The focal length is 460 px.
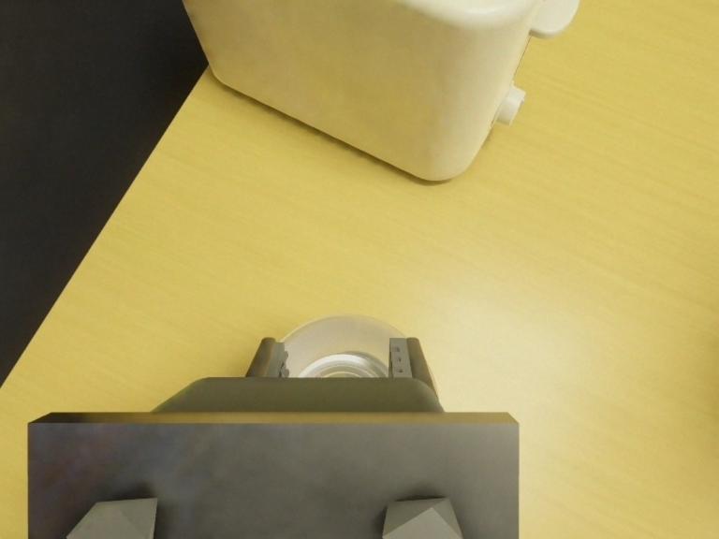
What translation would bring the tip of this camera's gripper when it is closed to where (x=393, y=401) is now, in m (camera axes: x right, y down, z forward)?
(0.007, -0.018, -0.085)

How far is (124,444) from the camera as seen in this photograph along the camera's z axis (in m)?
0.026

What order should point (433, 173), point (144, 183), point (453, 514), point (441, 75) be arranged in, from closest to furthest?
point (453, 514), point (441, 75), point (433, 173), point (144, 183)

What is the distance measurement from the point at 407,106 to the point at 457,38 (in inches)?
2.62

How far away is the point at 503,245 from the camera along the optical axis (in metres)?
0.352

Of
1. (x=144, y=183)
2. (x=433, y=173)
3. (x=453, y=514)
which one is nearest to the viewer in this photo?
(x=453, y=514)

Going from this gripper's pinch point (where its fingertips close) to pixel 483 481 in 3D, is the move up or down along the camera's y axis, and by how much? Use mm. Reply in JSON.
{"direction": "up", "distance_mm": 16}

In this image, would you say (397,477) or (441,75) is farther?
(441,75)

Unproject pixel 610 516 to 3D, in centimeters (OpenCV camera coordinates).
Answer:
(16.5, 16.2, 30.6)

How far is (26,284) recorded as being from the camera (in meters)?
0.414

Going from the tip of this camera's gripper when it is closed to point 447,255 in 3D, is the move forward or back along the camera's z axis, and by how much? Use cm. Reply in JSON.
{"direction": "forward", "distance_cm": 23.0}

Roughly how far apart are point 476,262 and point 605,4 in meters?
0.265

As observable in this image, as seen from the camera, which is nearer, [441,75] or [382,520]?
[382,520]

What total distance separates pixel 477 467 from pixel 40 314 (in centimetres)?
53.0

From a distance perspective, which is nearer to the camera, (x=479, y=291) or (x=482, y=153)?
(x=479, y=291)

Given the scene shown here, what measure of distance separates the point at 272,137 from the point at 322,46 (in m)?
0.121

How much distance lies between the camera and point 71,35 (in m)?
0.359

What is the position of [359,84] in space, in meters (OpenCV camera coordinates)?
(0.000, -0.112, 0.281)

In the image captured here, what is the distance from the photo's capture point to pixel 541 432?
0.319m

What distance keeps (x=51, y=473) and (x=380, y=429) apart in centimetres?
1.8

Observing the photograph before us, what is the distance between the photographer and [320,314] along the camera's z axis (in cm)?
33.9

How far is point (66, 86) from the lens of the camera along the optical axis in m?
0.372

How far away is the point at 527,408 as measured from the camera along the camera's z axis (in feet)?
1.059

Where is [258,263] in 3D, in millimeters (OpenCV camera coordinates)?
(-76, -5, 349)

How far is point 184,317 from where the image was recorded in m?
0.339

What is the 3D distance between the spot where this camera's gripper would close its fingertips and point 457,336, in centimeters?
22.9

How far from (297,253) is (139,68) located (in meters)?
0.263
